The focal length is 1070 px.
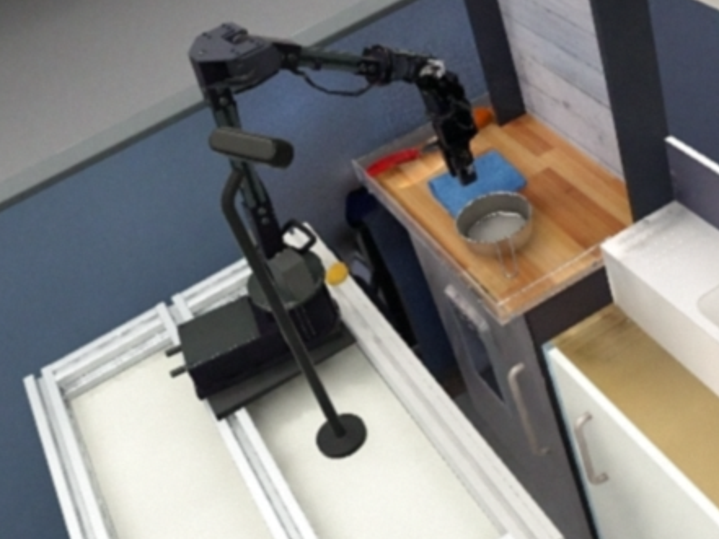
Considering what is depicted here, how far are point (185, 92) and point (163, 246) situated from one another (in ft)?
0.728

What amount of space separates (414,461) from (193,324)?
334 millimetres

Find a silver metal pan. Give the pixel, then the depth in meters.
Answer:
[489, 214], 1.400 meters

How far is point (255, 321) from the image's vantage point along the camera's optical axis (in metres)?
1.298

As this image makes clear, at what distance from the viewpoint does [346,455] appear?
4.016 ft

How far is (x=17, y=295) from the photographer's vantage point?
4.818 ft

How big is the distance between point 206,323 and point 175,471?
0.180 meters

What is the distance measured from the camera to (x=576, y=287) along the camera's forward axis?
1287mm

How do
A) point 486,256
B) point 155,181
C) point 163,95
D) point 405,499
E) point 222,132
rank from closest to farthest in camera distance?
1. point 222,132
2. point 405,499
3. point 486,256
4. point 155,181
5. point 163,95

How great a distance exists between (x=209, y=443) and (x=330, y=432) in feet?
0.529

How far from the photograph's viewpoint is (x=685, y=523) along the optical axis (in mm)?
1151

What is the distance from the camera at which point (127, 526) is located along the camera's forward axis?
1.254 metres

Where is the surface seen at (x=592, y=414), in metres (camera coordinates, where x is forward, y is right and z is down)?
(1.262, 0.277, 0.172)

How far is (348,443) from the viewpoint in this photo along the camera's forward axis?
1228mm

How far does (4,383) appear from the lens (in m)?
1.529

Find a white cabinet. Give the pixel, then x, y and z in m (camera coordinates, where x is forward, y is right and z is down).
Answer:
[636, 497], at (1.273, 0.331, 0.273)

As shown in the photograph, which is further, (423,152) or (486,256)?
(423,152)

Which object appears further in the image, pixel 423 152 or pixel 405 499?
pixel 423 152

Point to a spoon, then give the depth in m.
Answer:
(387, 163), 1.542 m

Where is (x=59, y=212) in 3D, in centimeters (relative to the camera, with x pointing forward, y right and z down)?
(143.3, -39.7, -7.6)
